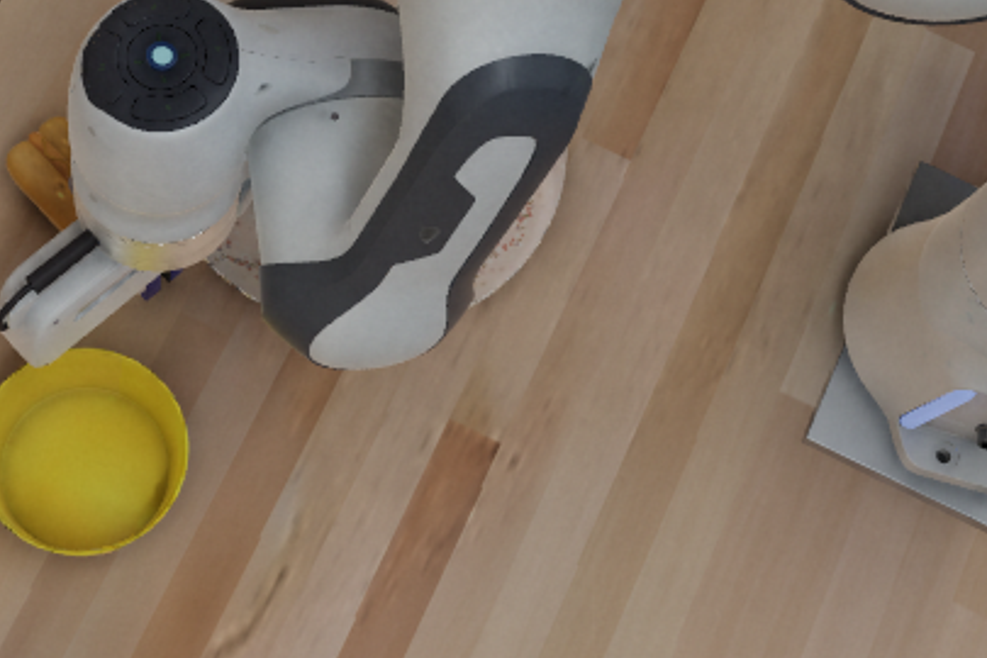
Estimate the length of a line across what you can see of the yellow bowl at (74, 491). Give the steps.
Real span ≈ 11.6 cm
Edges: (80, 349), (80, 555)
Span in the image = 555 - 349 = 206 px
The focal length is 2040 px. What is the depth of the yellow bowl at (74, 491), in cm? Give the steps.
Distance = focal length * real span / span in the image = 2040 * 11.6 / 206 = 114.9 cm
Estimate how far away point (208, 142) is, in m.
0.924
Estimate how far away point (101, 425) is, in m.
1.179
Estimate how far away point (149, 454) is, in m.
1.175
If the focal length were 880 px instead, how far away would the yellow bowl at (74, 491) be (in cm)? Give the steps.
Distance = focal length * real span / span in the image = 880 * 11.6 / 206 = 49.6 cm
